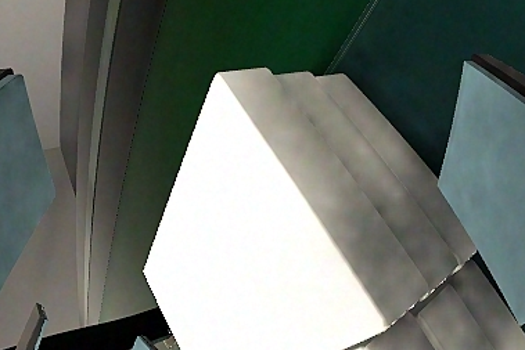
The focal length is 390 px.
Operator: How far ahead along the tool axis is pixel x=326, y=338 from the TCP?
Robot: 0.3 inches
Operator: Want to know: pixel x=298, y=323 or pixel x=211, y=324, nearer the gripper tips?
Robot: pixel x=298, y=323
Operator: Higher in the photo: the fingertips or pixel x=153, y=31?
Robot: pixel x=153, y=31
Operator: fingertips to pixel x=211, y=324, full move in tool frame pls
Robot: left by 0.5 inches / down by 5.8 inches / forward by 2.3 inches
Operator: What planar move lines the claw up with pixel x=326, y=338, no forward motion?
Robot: right by 1.2 inches / down by 3.2 inches
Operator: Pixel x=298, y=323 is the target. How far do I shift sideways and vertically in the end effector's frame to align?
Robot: right by 0.9 inches / down by 3.4 inches
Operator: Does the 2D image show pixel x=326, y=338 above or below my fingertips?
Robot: below
